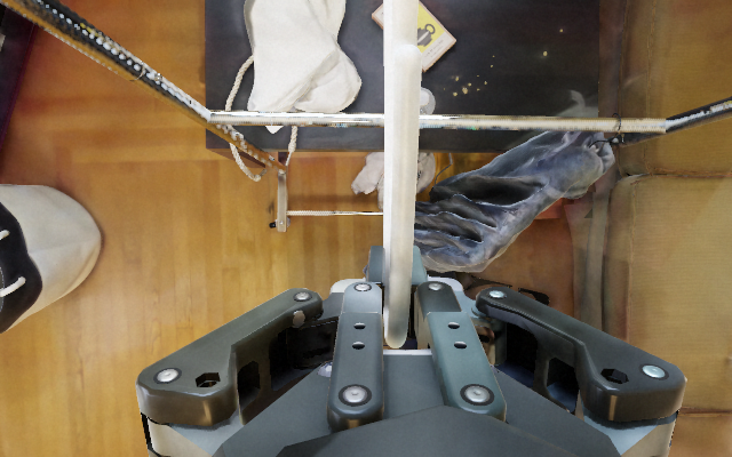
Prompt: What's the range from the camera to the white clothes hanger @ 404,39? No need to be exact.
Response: approximately 13 cm

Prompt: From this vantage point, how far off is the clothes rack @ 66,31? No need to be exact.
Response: approximately 39 cm

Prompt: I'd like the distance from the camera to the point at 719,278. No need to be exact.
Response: approximately 118 cm

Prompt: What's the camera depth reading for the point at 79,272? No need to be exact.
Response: approximately 152 cm

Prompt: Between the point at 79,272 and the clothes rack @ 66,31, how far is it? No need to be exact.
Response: approximately 132 cm

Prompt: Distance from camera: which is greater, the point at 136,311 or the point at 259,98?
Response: the point at 136,311

